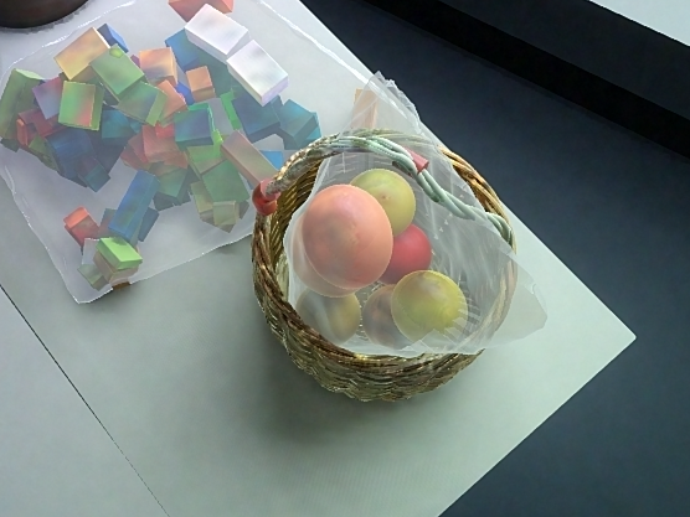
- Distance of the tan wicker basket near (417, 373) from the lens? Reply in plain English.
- Looking through the camera, the tan wicker basket near (417, 373) is about 0.62 m away.
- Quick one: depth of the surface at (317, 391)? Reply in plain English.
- Along the camera's viewing axis, the surface at (317, 391) is 0.73 m out.
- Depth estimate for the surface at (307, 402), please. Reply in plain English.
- In camera coordinates, the surface at (307, 402) has a depth of 0.72 m.
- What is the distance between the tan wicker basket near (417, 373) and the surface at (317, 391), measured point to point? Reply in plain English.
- The 3D distance between the tan wicker basket near (417, 373) and the surface at (317, 391) comes to 0.13 m.
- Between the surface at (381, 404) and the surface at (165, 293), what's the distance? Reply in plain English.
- As the crow flies, the surface at (381, 404) to the surface at (165, 293) is 0.22 m.
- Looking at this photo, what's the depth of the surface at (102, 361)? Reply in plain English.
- The camera sees the surface at (102, 361) at a depth of 0.74 m.
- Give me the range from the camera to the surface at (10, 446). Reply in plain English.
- Seen from the camera, the surface at (10, 446) lies at a depth of 0.72 m.
